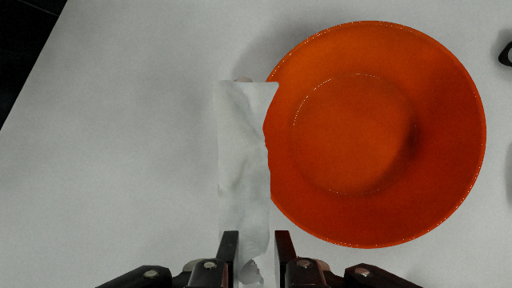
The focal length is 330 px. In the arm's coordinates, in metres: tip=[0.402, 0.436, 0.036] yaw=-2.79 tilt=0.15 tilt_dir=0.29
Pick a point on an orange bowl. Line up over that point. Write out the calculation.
Orange bowl: pixel (335, 147)
Where the gripper would land: (276, 197)
Offset right in the picture ≈ 0.051 m
Offset up in the picture ≈ 0.038 m
Picture right, in the arm's axes = (cos(yaw), sin(yaw)) = (cos(-2.79), sin(-2.79)) = (-0.939, -0.344)
Picture up, in the arm's axes = (-sin(yaw), cos(yaw)) = (0.344, -0.939)
Move = offset right × picture right + offset up × picture up = 0.051 × (-0.939, -0.344) + 0.038 × (0.344, -0.939) = (-0.035, -0.053) m
Target = tip + move = (0.402, 0.436) + (-0.035, -0.053) = (0.367, 0.383) m
Distance to move = √((-0.035)² + (-0.053)²) = 0.064 m
Lined up to begin with (within 0.02 m)? 0.064 ≥ 0.02, so no
